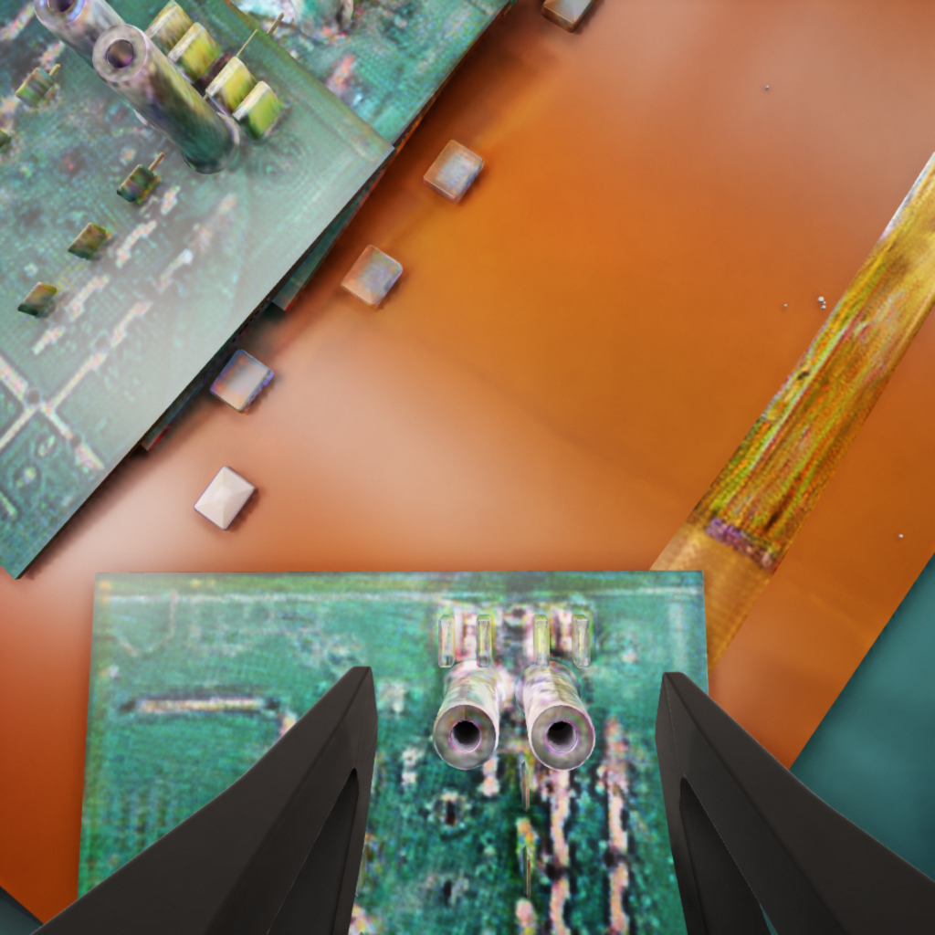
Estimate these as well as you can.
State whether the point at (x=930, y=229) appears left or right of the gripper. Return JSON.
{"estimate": "right"}
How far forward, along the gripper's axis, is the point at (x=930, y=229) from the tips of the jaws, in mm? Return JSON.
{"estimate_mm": 78}
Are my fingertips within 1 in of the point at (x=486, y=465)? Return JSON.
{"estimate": false}
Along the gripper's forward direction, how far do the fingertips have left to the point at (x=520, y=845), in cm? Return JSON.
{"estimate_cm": 0.6}
